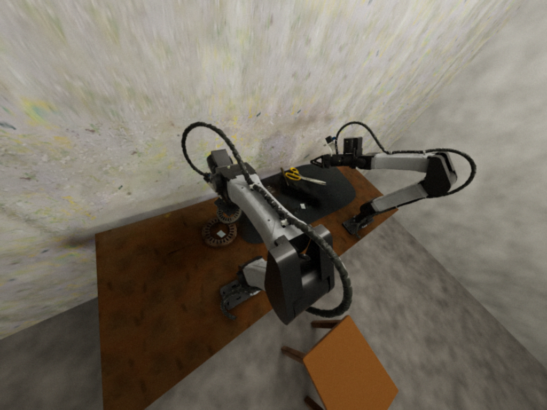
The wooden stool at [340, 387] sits 26.8 in from the camera.
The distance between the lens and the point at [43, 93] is 12.7 in.
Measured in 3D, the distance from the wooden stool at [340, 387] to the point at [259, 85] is 47.4 in.
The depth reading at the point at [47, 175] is 16.7 in.
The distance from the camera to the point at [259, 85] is 21.0 in.
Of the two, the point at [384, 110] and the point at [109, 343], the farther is the point at [384, 110].
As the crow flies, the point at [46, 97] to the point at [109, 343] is 22.8 in.
